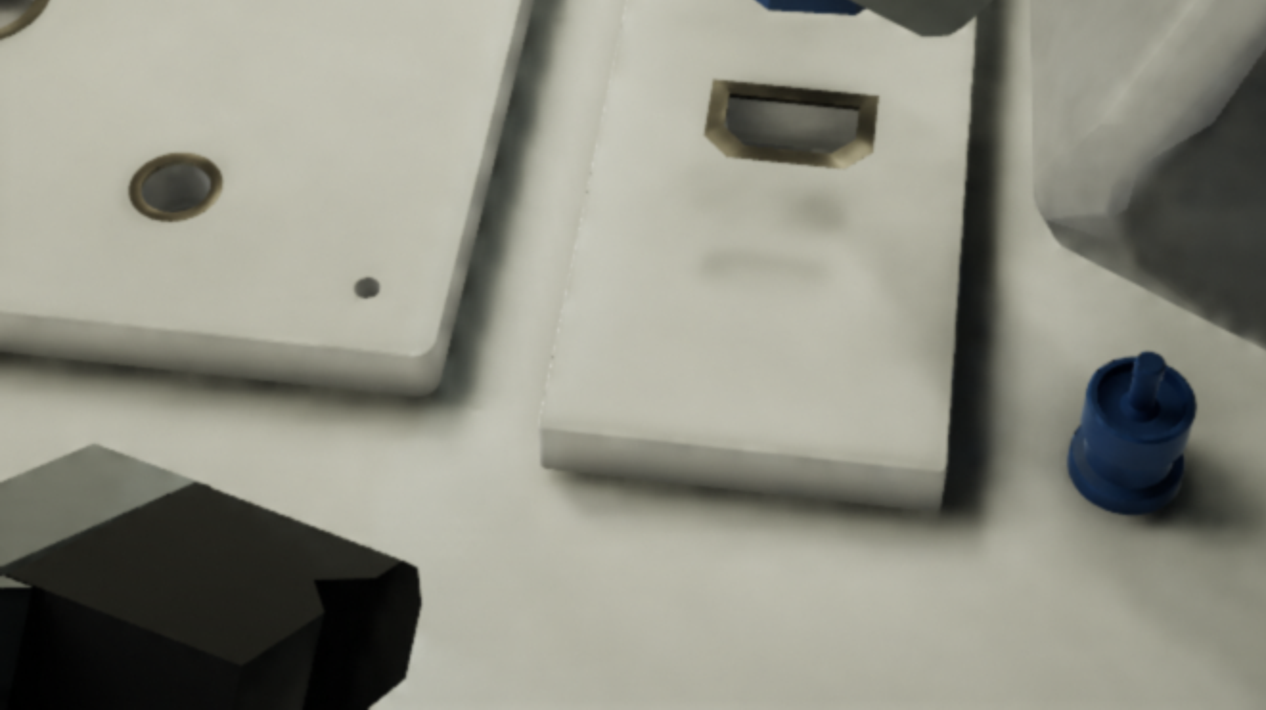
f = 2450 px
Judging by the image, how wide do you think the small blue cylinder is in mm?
about 13 mm
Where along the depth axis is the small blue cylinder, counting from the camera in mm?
about 300 mm
